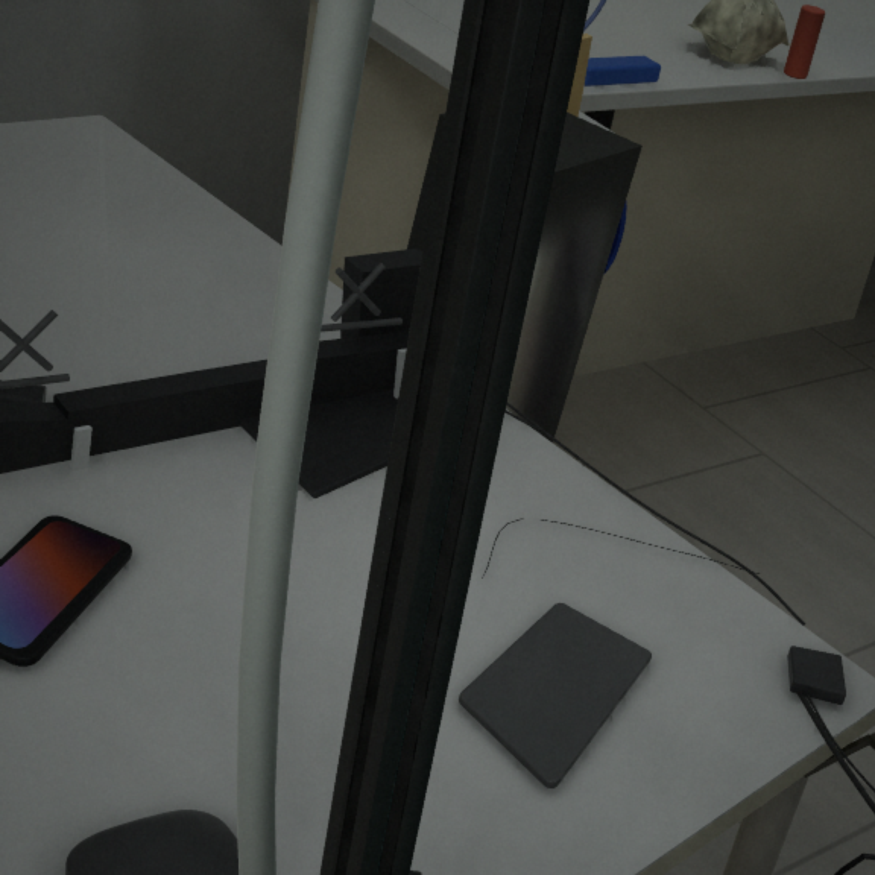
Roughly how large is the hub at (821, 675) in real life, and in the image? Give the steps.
Physical size ≈ 4.2 cm
Edges: (788, 669), (844, 680)
Apparent size = √((844 − 788)² + (680 − 669)²) = 57 px
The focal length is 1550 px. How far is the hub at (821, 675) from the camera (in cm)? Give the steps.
Depth = focal length × physical size ÷ apparent size = 1550 × 4.2 ÷ 57 = 114.2 cm
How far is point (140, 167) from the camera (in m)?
1.704
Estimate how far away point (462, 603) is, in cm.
42.3
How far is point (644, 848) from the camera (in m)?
0.983
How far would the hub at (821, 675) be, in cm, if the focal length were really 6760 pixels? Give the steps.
Depth = focal length × physical size ÷ apparent size = 6760 × 4.2 ÷ 57 = 498.1 cm
